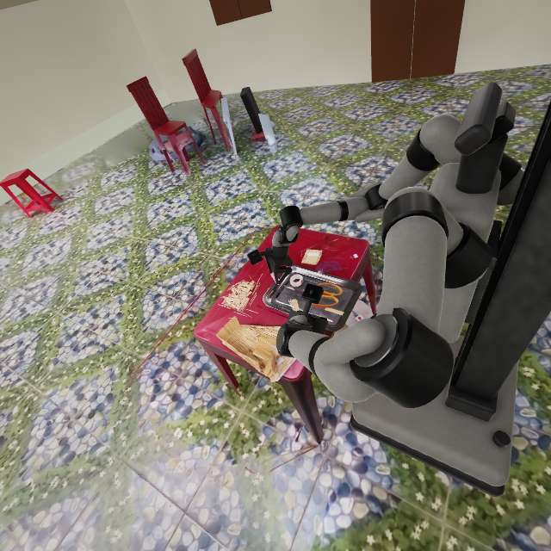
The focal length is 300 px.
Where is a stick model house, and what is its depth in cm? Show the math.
Location: (261, 343)
Edges: (231, 319), (290, 365)
Apparent span = sqrt((290 - 231)**2 + (365 - 319)**2) = 75 px
Real span ~ 24.8 cm
Distance = focal length * real span / apparent span = 300 * 24.8 / 75 = 99.2 cm
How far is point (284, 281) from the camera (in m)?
1.155
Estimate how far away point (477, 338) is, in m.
0.759
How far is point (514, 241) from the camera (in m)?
0.547
